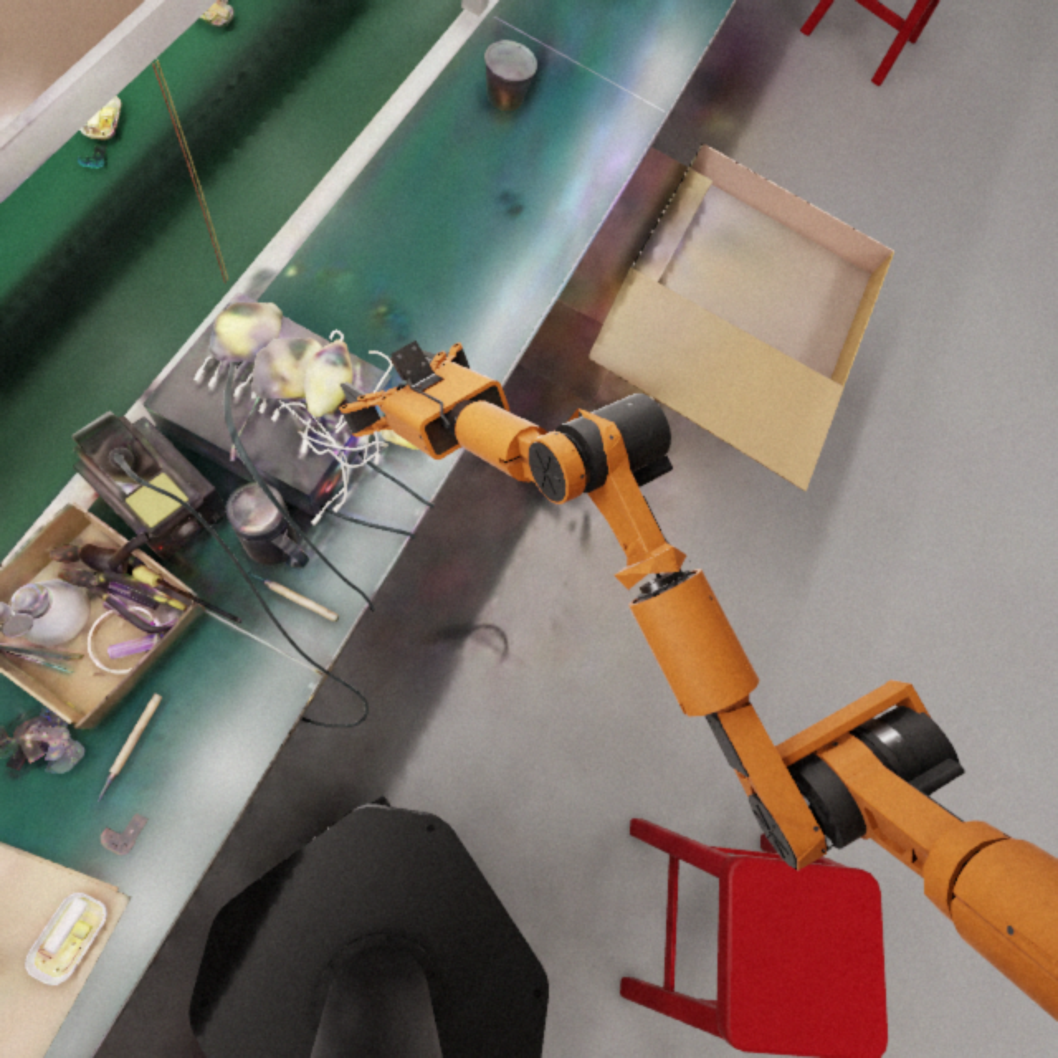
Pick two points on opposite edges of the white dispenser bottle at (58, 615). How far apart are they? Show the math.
Physical size ≈ 7.9 cm
Edge pixels: (51, 646), (67, 582)
Apparent size = sqrt((67 - 51)^2 + (646 - 582)^2) = 66 px
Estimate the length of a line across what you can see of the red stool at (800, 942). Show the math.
Physical size ≈ 39.2 cm
Edge pixels: (666, 933), (884, 949)
Apparent size = sqrt((884 - 666)^2 + (949 - 933)^2) = 219 px
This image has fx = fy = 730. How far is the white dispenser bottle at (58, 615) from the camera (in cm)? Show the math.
Distance = focal length * physical size / apparent size = 730 * 7.9 / 66 = 87.4 cm
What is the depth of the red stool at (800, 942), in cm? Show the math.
Distance = focal length * physical size / apparent size = 730 * 39.2 / 219 = 130.7 cm
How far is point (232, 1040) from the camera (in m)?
1.090
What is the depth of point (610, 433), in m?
0.516
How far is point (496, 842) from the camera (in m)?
1.612
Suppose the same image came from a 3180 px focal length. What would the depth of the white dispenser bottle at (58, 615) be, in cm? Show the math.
Distance = focal length * physical size / apparent size = 3180 * 7.9 / 66 = 380.6 cm
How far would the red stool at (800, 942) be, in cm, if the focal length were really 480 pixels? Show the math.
Distance = focal length * physical size / apparent size = 480 * 39.2 / 219 = 85.9 cm
